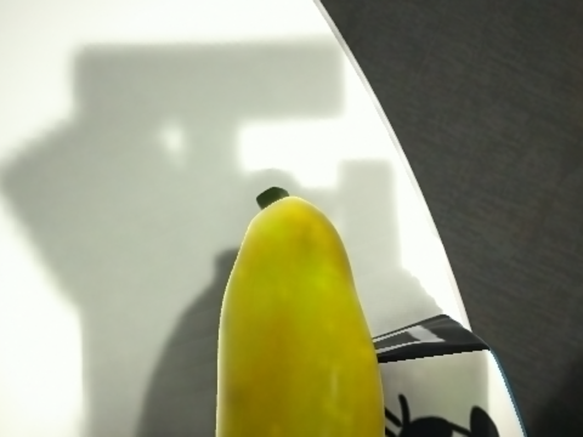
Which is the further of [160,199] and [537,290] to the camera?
[537,290]

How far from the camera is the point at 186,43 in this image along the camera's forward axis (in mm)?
256

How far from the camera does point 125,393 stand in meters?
0.250

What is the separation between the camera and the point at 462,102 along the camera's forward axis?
997 millimetres

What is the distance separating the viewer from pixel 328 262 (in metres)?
0.156

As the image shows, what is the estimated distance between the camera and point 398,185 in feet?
0.830

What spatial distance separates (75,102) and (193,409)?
0.129 m

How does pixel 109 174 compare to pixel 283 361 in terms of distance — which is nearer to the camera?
pixel 283 361

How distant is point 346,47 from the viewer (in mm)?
256

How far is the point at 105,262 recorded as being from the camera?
0.828 feet

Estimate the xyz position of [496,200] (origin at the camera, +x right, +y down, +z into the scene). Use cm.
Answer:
(30.8, -2.7, 98.9)

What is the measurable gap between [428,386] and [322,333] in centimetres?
4.5

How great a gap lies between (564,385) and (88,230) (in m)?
0.900

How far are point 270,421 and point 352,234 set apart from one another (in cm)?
12.5

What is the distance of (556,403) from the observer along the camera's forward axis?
97.2 cm

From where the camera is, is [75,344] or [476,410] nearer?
[476,410]

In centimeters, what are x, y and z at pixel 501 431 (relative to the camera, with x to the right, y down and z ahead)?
(5.4, 5.5, 16.9)
